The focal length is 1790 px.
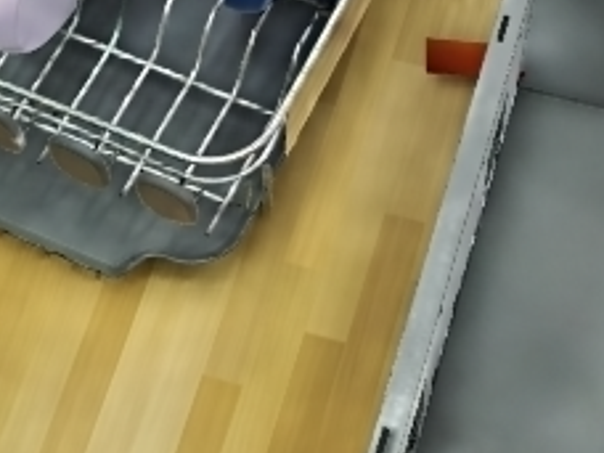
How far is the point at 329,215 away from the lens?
1183mm

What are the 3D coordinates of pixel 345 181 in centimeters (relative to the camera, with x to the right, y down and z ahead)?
(2.9, -3.0, 119.6)

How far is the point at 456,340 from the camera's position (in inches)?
44.89

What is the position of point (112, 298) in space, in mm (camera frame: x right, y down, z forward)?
(-122, 46, 1152)

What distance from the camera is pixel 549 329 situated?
1.145 m

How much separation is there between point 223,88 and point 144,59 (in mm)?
59

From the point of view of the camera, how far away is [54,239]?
1.148 metres

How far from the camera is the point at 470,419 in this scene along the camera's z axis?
111.5cm

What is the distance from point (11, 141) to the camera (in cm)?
108.1

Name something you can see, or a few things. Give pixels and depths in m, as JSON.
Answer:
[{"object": "pale plate", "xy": [19, 11], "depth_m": 1.055}]

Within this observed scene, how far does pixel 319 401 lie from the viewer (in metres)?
1.121

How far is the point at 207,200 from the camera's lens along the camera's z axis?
116.1cm
